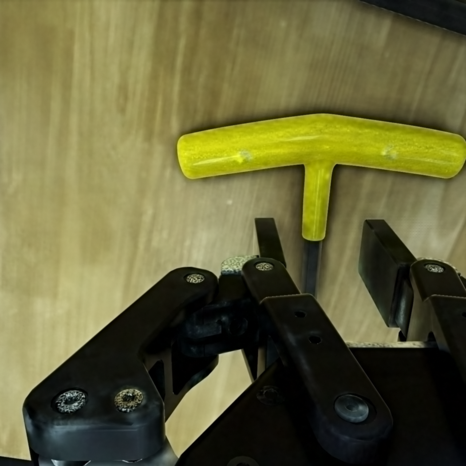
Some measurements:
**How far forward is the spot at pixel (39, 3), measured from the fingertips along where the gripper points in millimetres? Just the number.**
25

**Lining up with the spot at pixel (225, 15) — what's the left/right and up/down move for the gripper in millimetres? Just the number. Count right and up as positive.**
[-33, 76]

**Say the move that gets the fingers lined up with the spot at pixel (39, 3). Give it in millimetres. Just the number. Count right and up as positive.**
[-97, 80]

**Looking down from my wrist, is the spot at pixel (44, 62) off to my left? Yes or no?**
Yes

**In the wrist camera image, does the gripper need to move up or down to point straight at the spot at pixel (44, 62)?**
up

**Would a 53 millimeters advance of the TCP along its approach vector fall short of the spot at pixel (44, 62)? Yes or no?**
No

